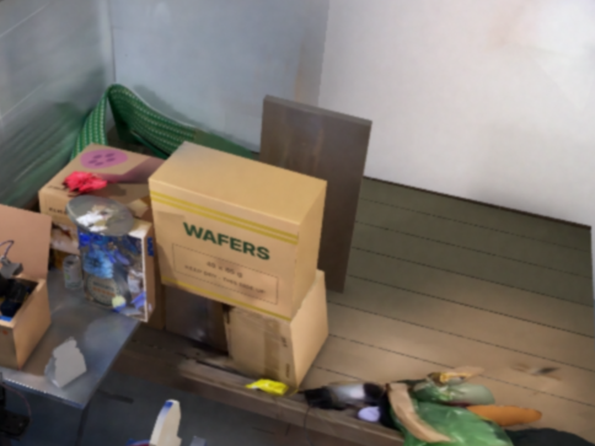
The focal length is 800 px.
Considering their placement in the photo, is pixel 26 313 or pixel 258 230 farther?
pixel 26 313

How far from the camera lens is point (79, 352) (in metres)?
2.549

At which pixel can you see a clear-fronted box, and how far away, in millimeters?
(116, 285), 2743 millimeters

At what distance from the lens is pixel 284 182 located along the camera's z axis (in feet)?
8.047

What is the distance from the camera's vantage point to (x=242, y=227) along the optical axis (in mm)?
2396

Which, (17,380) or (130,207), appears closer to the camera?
(17,380)

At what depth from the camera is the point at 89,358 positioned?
8.655 ft

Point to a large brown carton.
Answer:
(239, 254)

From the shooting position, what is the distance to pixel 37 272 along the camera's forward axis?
262.5 centimetres

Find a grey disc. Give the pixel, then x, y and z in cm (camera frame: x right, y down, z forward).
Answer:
[121,219], at (-58.7, -1.2, 263.5)

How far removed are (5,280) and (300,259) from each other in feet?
3.067

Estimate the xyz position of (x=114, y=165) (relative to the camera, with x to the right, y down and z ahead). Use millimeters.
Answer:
(-676, -214, 2928)

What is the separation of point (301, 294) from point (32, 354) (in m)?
0.916

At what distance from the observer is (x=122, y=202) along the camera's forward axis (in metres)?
2.748

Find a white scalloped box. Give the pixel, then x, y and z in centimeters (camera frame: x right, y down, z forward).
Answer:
(64, 356), at (-73.8, 42.4, 250.8)

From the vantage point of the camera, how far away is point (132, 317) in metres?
2.804

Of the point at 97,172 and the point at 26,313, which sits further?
the point at 97,172

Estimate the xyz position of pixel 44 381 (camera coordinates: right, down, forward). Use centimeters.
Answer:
(-81.2, 50.9, 254.4)

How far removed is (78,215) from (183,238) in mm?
384

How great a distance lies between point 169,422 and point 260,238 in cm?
60.2

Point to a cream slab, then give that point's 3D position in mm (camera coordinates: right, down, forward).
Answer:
(167, 424), at (-380, 590, 2328)

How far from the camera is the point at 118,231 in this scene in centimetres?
258.3
